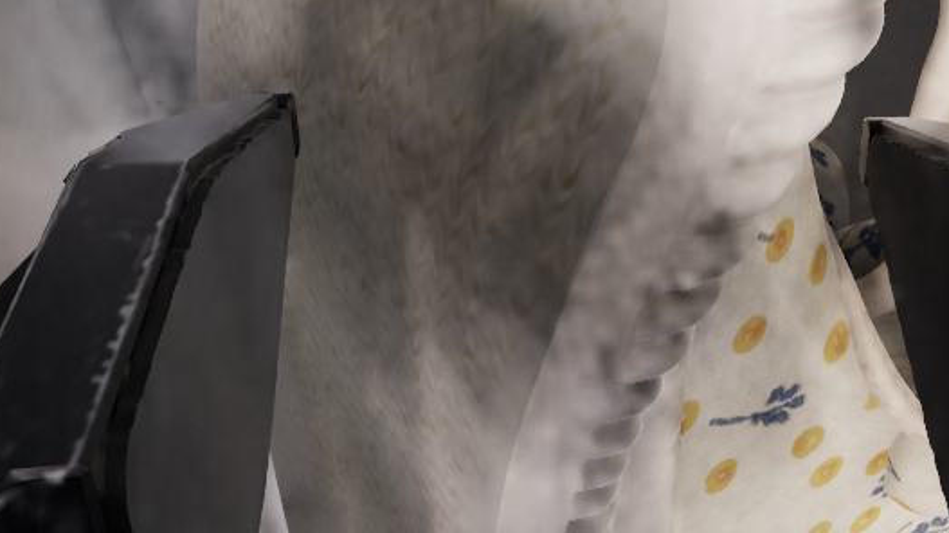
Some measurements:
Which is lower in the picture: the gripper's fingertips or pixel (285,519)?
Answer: Pixel (285,519).
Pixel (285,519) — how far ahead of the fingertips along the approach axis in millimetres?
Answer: 40 millimeters.
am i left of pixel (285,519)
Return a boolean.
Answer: False
